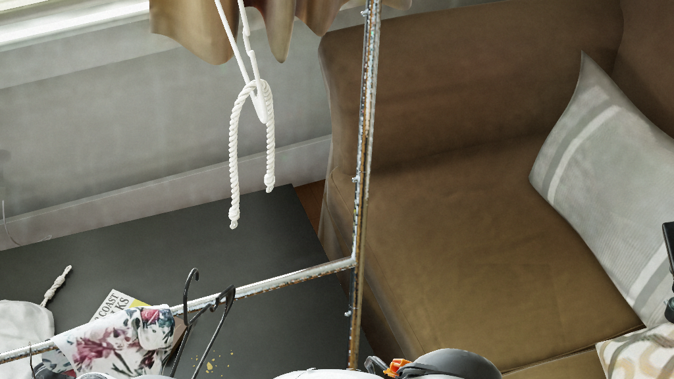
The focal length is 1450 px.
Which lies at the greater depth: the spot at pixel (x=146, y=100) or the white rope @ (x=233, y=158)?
the spot at pixel (x=146, y=100)
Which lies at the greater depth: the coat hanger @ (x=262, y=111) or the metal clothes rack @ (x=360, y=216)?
the metal clothes rack
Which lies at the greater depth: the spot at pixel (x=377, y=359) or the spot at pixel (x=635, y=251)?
the spot at pixel (x=635, y=251)
